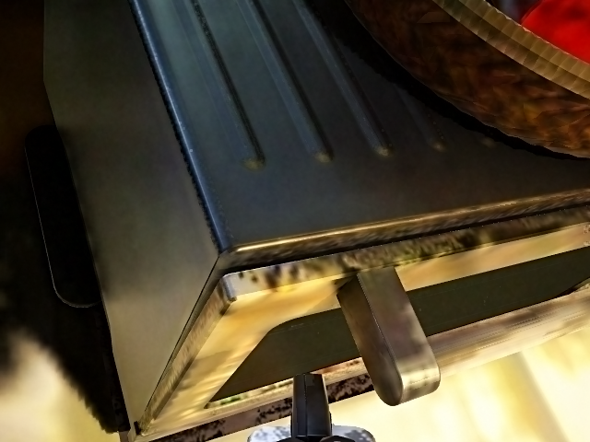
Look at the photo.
How far laterally do the gripper fingers have to travel to be aligned with pixel <105, 49>, in cm?
Answer: left: 9.4 centimeters
Pixel <538, 4>: still ahead of the fingertips after they advance 3.7 centimeters in the direction they face? (Y/N)
Answer: Y
which way to nudge the arm for pixel <538, 4>, left or right
Answer: right
